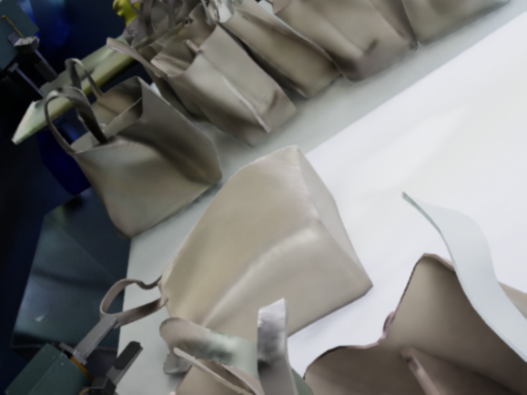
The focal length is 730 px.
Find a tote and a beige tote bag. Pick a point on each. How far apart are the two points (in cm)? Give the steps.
Tote: at (250, 19), depth ≈ 144.5 cm
Beige tote bag: at (136, 188), depth ≈ 149.9 cm
Offset across the image ≈ 40.5 cm
Depth offset = 149.9 − 144.5 = 5.4 cm
Total distance = √(offset across the image² + depth offset²) = √(40.5² + 5.4²) = 40.9 cm
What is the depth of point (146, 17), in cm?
175.6
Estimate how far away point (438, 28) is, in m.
1.323
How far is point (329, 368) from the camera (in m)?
0.584
